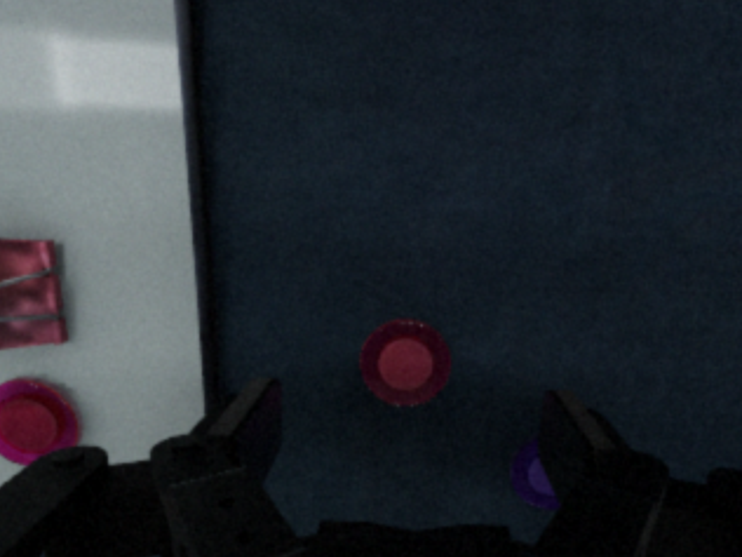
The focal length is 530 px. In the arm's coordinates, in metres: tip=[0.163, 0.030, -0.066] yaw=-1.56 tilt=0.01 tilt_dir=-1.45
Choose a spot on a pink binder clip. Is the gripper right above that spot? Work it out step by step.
Pink binder clip: at (19, 320)
Where the gripper would land: (411, 379)
Gap right in the image ≈ -0.119 m
Gap up in the image ≈ 0.017 m
Image right, in the arm's axes = (cos(yaw), sin(yaw)) = (cos(-1.56), sin(-1.56)) = (0.011, -1.000)
Image up, in the arm's axes = (-sin(yaw), cos(yaw)) = (1.000, 0.011)
Move = gap right · image right + gap up · image up = -0.119 · (0.011, -1.000) + 0.017 · (1.000, 0.011) = (0.016, 0.119) m
New position = tip + move = (0.163, 0.030) + (0.016, 0.119) = (0.179, 0.149) m
Length of the move = √(0.016² + 0.119²) = 0.120 m
Lined up (within 0.02 m)? 0.120 ≥ 0.02, so no
